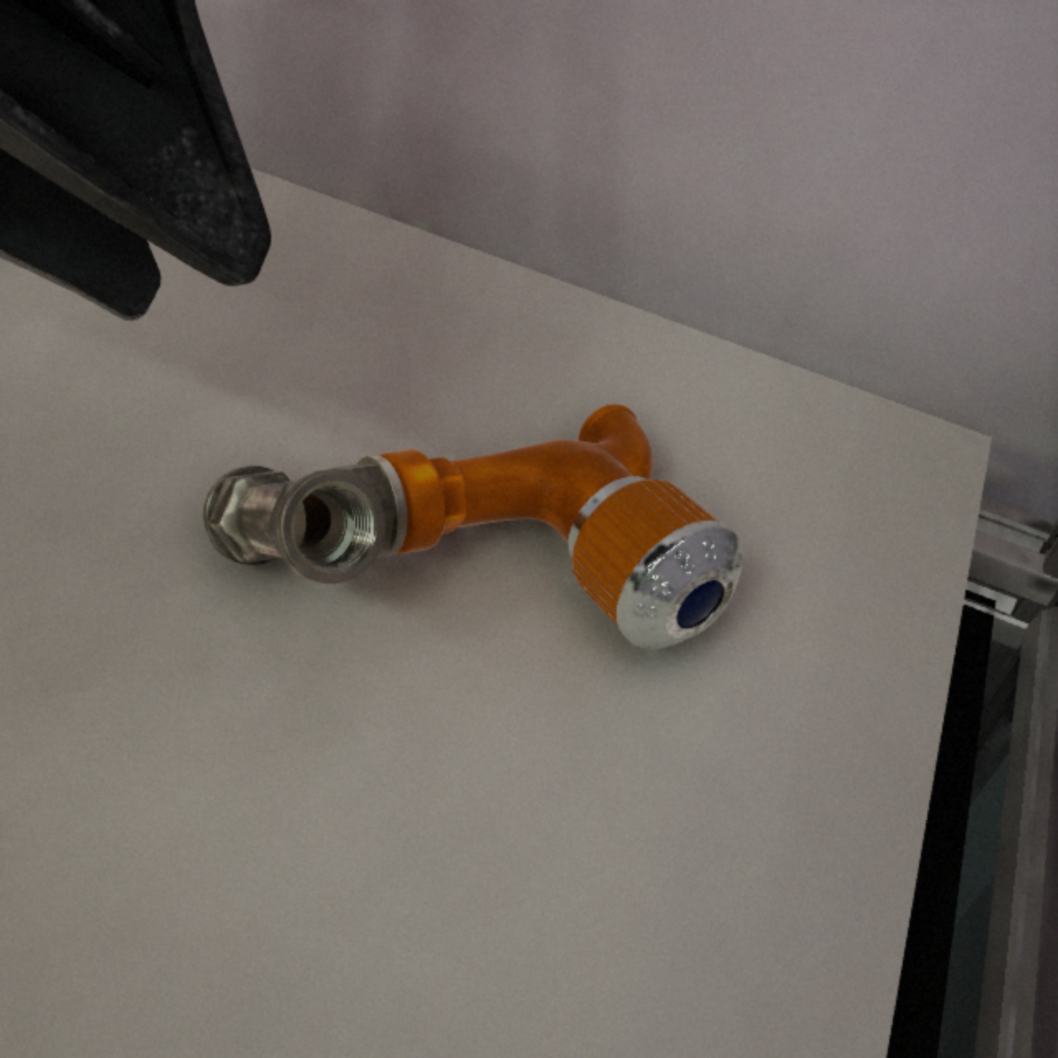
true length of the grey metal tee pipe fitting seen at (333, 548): 54 millimetres.
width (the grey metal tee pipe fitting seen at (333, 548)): 23 millimetres.
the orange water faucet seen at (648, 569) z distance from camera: 272 millimetres.
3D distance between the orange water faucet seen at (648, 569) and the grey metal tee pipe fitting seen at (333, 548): 76 millimetres.
